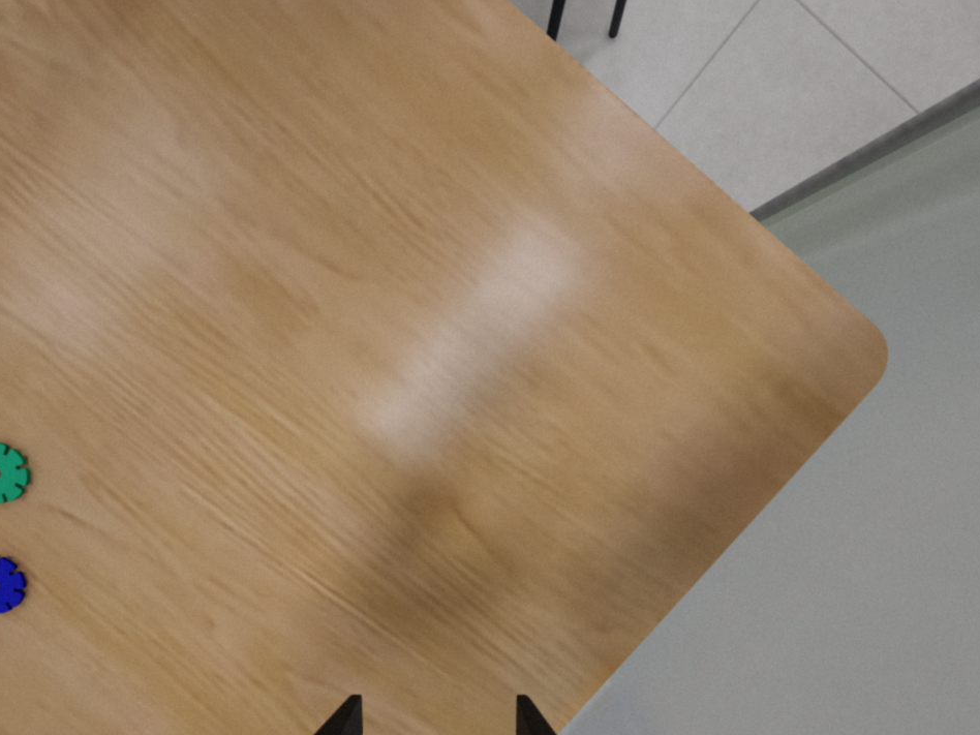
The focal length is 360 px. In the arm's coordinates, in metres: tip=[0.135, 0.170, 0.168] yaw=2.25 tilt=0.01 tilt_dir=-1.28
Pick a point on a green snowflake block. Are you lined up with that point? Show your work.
Green snowflake block: pixel (9, 490)
Going straight down, the gripper lands at: (449, 553)
Error right in the image ~ -0.235 m
Error up in the image ~ 0.035 m
Image right, in the arm's axes = (cos(yaw), sin(yaw)) = (cos(2.25), sin(2.25)) = (-0.628, 0.778)
Image up, in the arm's axes = (-sin(yaw), cos(yaw)) = (-0.778, -0.628)
Move = error right * image right + error up * image up = -0.235 * (-0.628, 0.778) + 0.035 * (-0.778, -0.628) = (0.120, -0.205) m
New position = tip + move = (0.135, 0.170) + (0.120, -0.205) = (0.255, -0.035) m
Length of the move = sqrt(0.120**2 + (-0.205)**2) = 0.238 m
Lined up (within 0.02 m)? 0.238 >= 0.02, so no
